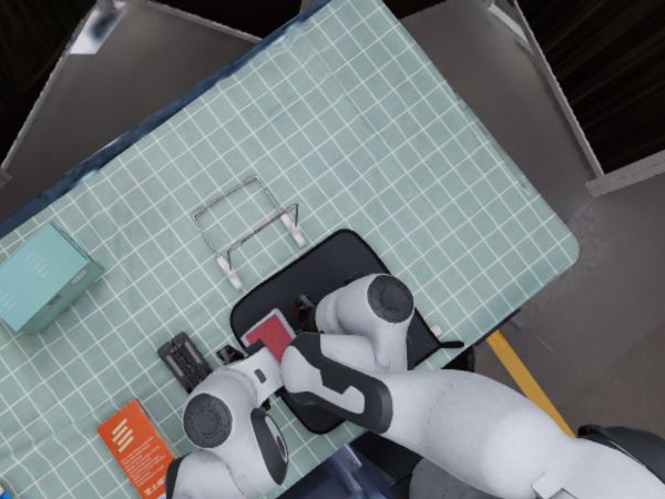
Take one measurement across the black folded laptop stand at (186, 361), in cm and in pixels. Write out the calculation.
Physical size ≈ 6.1 cm
Edges: (171, 373), (199, 352)
Size in pixels = √((199 - 171)² + (373 - 352)²) = 35 px
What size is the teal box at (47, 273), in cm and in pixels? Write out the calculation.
Physical size ≈ 16.5 cm
Edges: (2, 317), (78, 244)
Size in pixels = √((78 - 2)² + (317 - 244)²) = 105 px
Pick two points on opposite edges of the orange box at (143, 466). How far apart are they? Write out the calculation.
Physical size ≈ 9.4 cm
Edges: (127, 477), (172, 447)
Size in pixels = √((172 - 127)² + (477 - 447)²) = 54 px
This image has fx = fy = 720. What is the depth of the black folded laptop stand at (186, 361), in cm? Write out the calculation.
Distance from the camera = focal length × physical size / size in pixels = 720 × 6.1 / 35 = 125.5 cm
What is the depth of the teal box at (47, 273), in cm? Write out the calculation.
Distance from the camera = focal length × physical size / size in pixels = 720 × 16.5 / 105 = 113.1 cm
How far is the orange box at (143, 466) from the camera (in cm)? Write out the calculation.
Distance from the camera = focal length × physical size / size in pixels = 720 × 9.4 / 54 = 125.3 cm
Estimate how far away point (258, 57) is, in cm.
136.5
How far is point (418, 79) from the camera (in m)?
1.377
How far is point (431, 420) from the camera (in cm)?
75.2
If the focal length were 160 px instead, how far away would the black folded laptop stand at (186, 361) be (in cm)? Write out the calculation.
Distance from the camera = focal length × physical size / size in pixels = 160 × 6.1 / 35 = 27.9 cm
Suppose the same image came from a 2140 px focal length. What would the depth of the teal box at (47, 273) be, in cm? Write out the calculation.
Distance from the camera = focal length × physical size / size in pixels = 2140 × 16.5 / 105 = 336.3 cm
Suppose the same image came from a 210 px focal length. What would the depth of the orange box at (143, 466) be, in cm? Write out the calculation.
Distance from the camera = focal length × physical size / size in pixels = 210 × 9.4 / 54 = 36.6 cm
